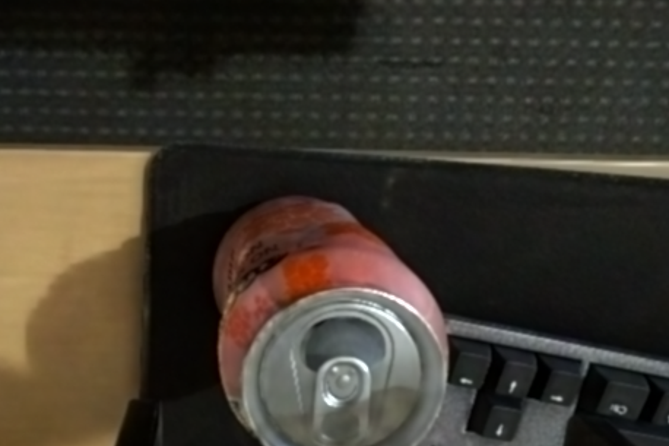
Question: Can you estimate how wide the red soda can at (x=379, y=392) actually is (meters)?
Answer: 0.062

